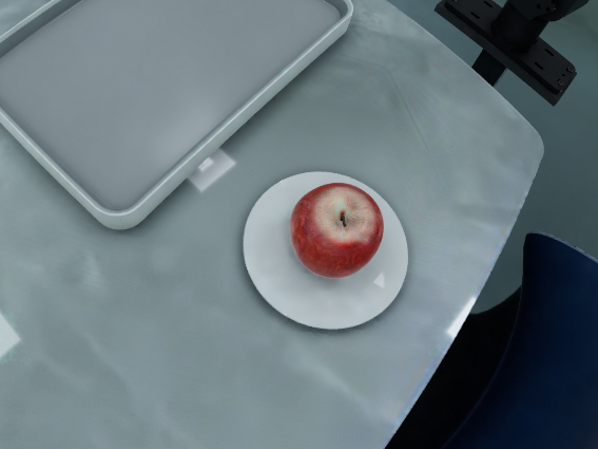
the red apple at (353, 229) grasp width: 8.2 cm
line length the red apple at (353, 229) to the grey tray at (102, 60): 32.7 cm
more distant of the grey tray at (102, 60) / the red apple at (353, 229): The grey tray
